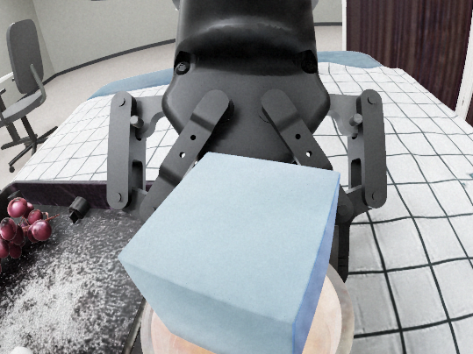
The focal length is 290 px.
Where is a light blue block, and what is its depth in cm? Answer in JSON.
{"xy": [239, 244], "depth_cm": 6.9}
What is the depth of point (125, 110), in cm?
12.8
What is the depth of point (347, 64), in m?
0.551
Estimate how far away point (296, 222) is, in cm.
7.1
